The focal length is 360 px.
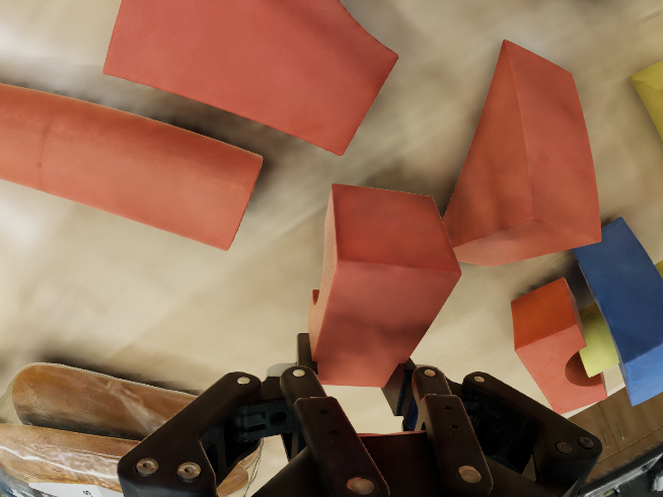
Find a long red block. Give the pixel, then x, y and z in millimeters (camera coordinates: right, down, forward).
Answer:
[163,175], at (-51, -24, 103)

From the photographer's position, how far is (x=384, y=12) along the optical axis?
110mm

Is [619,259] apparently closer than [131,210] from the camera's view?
No

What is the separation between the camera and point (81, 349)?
0.653 feet

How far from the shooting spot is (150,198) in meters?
0.105

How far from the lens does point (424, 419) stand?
0.094 metres

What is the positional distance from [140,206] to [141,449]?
75mm

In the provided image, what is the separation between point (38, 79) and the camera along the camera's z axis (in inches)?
4.08

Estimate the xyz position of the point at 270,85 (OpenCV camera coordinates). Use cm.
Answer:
(-1.5, -4.4, 8.9)

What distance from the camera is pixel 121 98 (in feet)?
0.384

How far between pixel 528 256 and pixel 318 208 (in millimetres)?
94

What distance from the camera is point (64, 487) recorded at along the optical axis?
0.502 feet

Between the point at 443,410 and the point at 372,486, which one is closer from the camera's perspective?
the point at 372,486

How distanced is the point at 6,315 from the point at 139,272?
13.0 centimetres

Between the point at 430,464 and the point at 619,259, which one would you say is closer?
the point at 430,464

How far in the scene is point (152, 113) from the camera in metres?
0.123

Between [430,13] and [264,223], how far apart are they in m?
0.110

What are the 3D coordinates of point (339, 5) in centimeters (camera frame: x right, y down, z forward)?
(0.4, -6.2, 7.8)
